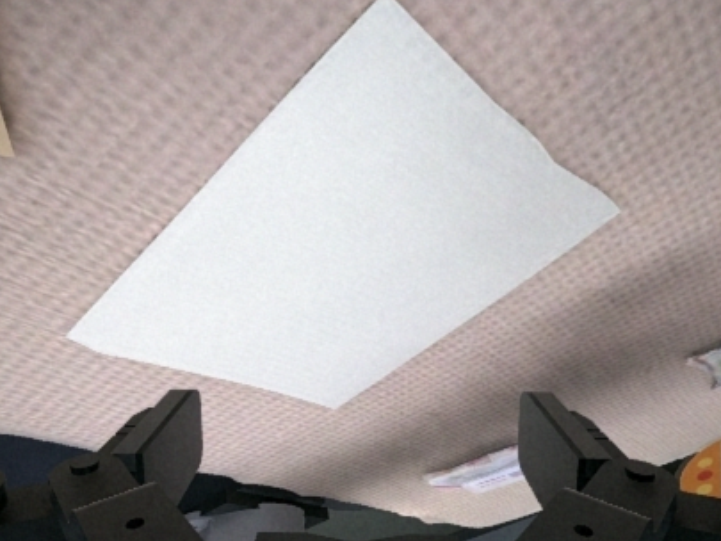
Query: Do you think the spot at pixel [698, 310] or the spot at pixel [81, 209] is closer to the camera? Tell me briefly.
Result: The spot at pixel [81, 209], by the look of it.
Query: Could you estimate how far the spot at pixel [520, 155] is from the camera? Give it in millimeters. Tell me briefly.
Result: About 289 millimeters.
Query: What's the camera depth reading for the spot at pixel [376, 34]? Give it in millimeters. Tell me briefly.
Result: 222 millimeters, roughly.
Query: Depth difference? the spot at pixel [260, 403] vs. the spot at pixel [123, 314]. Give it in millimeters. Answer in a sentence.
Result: My estimate is 124 millimeters.
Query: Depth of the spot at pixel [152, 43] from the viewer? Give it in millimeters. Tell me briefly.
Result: Estimated at 209 millimeters.
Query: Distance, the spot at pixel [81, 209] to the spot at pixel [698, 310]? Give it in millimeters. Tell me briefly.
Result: approx 483 millimeters
